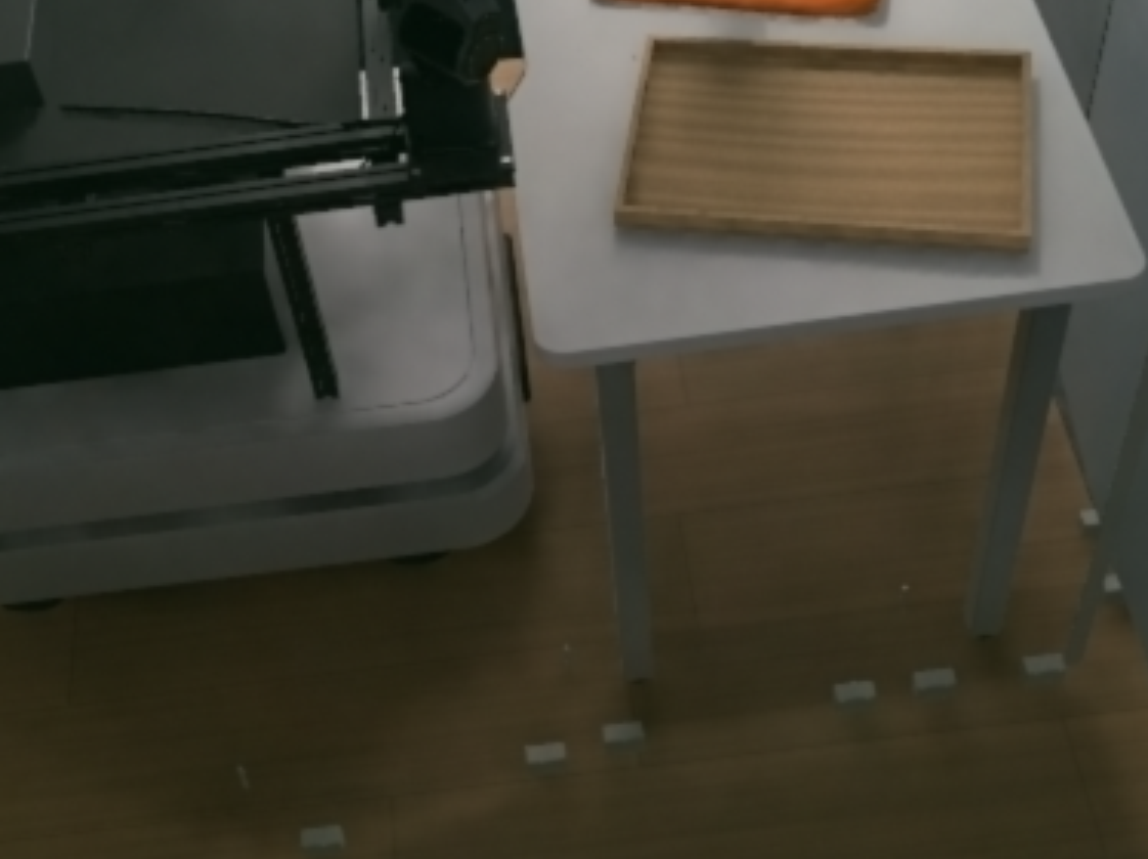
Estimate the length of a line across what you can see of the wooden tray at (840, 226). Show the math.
Real span ≈ 39.4 cm
Opposite edges: (620, 213), (1021, 238)
Apparent span = √((1021 − 620)² + (238 − 213)²) = 402 px
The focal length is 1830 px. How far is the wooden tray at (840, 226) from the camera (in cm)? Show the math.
Distance = focal length × real span ÷ apparent span = 1830 × 39.4 ÷ 402 = 179.4 cm
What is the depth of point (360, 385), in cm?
230.7
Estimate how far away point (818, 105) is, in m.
1.953
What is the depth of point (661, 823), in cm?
226.4
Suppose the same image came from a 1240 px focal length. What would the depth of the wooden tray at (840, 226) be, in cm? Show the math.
Distance = focal length × real span ÷ apparent span = 1240 × 39.4 ÷ 402 = 121.5 cm
